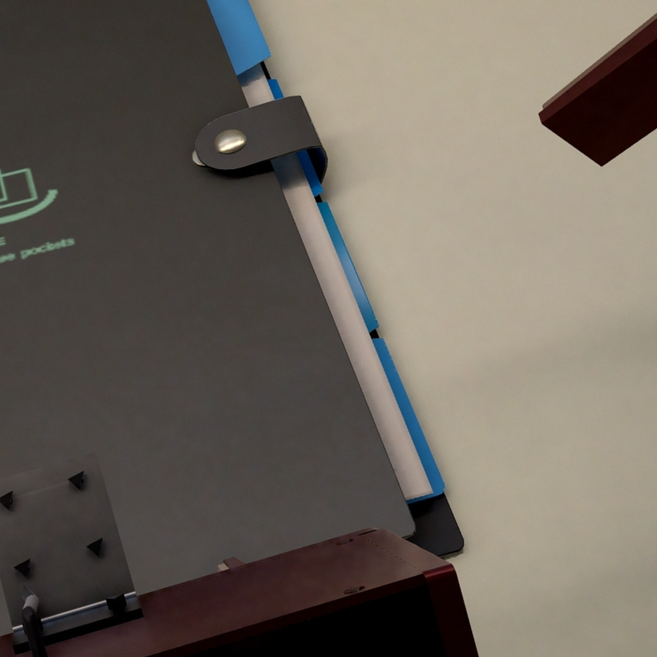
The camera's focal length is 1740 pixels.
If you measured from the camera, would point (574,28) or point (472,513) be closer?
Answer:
Point (472,513)
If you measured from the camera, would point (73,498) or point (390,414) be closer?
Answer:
Point (73,498)
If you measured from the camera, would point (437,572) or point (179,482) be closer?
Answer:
Point (437,572)
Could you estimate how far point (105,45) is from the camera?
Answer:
62.2 cm
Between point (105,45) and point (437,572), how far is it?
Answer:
34.7 cm
